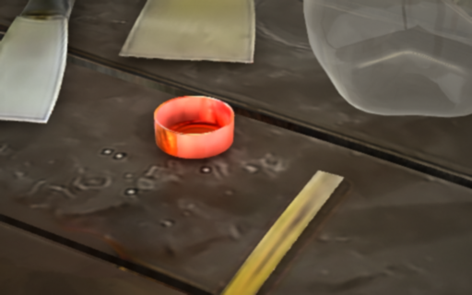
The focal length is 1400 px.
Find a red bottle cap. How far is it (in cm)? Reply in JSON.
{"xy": [185, 116], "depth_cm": 54.4}
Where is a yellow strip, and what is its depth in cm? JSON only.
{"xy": [299, 212], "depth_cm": 48.9}
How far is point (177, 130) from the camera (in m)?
0.539
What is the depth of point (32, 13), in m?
0.606
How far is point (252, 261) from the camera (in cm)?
46.5
